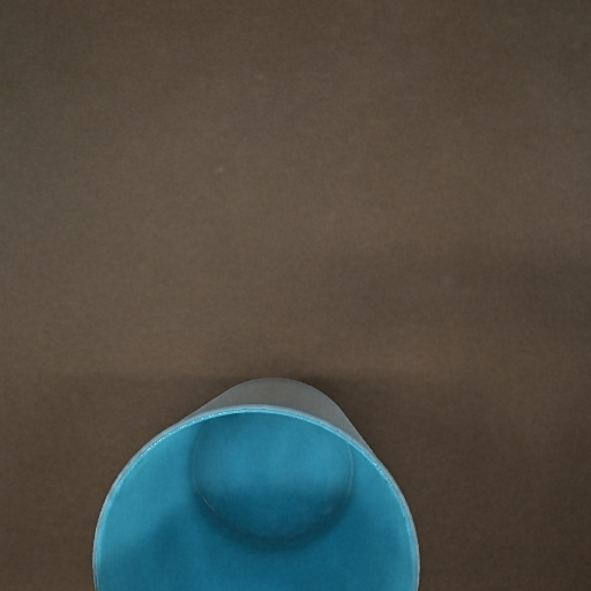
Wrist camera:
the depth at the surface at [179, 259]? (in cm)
The depth is 23.7 centimetres.
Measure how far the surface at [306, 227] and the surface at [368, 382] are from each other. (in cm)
Approximately 5.6 centimetres.
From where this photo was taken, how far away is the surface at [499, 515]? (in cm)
About 24.0 centimetres from the camera.
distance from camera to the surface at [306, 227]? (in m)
Approximately 0.235 metres.
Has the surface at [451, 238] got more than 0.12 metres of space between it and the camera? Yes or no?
Yes.
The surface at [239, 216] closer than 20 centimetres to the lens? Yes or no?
No.
